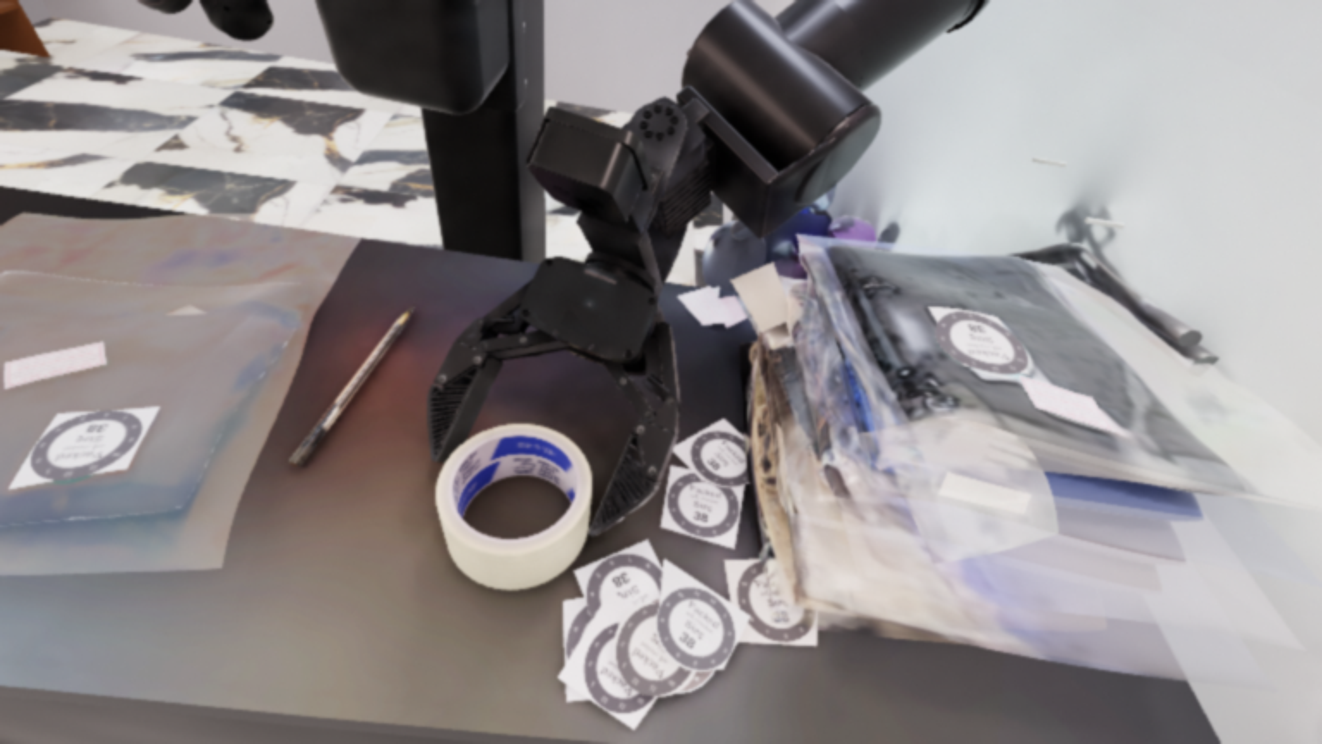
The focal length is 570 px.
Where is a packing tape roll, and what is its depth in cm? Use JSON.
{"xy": [467, 460], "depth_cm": 35.5}
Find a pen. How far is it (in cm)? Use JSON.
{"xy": [312, 440], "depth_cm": 39.1}
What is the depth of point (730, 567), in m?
0.376
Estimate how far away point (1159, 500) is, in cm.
32.9
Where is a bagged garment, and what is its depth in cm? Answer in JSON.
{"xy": [999, 400], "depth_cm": 31.5}
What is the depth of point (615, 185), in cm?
25.0
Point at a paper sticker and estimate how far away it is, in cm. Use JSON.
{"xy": [594, 653], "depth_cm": 32.4}
